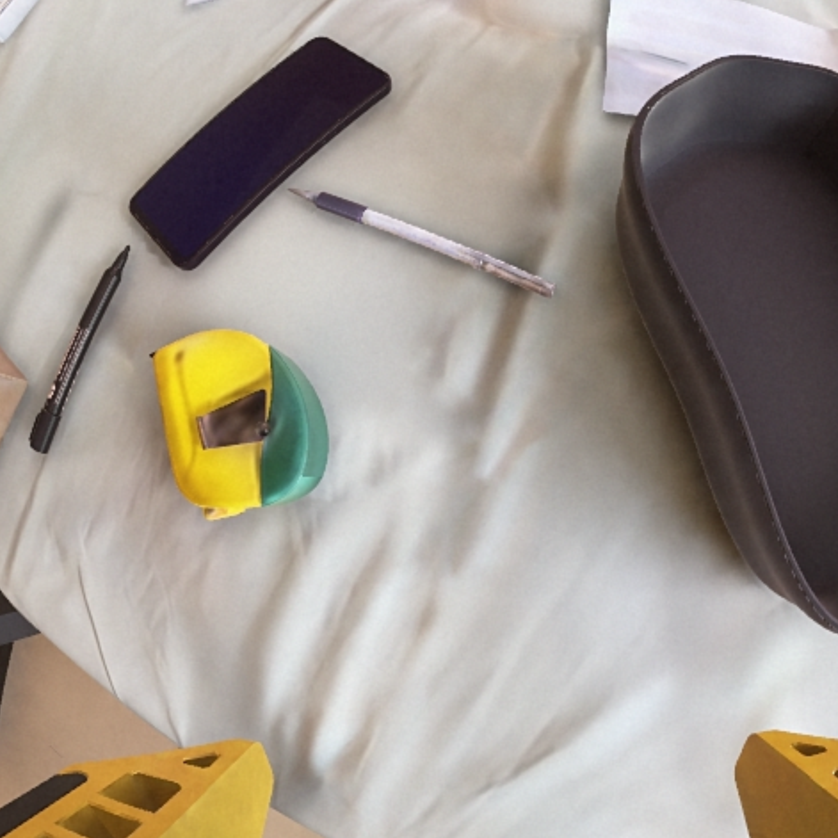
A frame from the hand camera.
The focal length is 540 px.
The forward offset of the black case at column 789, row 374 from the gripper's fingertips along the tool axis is 19.1 cm.
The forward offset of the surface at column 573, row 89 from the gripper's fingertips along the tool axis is 26.5 cm.
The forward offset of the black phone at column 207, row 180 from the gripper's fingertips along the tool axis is 23.0 cm.
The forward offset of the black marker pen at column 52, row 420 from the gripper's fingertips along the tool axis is 17.5 cm.
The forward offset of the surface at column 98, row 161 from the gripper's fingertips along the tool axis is 25.6 cm.
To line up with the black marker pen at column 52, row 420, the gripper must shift left.
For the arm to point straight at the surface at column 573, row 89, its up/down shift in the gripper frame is 20.7 cm up.
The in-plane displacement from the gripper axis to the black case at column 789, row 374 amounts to 16.4 cm to the right and 4.2 cm up.
